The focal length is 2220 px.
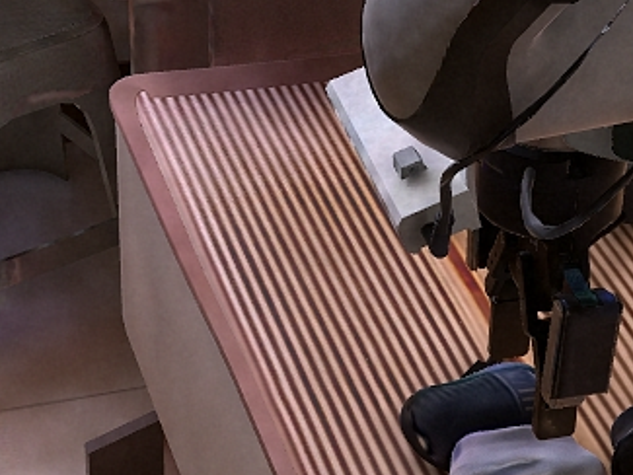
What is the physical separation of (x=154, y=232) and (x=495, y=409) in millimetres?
365

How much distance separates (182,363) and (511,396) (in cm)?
31.8

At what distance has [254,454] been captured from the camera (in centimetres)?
131.2

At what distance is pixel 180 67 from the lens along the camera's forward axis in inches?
76.56

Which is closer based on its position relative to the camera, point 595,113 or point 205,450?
point 595,113

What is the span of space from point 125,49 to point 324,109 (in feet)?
2.781

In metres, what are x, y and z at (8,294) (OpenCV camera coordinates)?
(-0.302, 0.056, 2.183)

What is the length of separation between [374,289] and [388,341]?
56 mm

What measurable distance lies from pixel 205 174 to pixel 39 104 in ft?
1.849

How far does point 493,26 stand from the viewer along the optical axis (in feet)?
2.810

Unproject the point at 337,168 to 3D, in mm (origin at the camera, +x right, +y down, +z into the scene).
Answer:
(15, -47, 1515)

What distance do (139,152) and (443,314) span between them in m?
0.272

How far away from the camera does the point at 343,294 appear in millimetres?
1389

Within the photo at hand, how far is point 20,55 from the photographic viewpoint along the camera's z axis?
2.007m

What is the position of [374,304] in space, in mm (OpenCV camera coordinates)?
(36, 42, 1380)

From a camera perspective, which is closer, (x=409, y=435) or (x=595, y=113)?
(x=595, y=113)

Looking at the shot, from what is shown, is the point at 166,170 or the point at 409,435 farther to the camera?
the point at 166,170

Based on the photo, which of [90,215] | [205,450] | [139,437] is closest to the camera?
[205,450]

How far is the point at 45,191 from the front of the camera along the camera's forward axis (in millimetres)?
2342

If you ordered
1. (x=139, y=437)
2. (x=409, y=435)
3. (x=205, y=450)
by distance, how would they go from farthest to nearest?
(x=139, y=437) > (x=205, y=450) > (x=409, y=435)

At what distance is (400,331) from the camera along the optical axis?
135.7 cm

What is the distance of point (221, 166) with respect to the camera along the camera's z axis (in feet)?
4.967

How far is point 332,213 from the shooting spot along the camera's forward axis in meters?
1.467
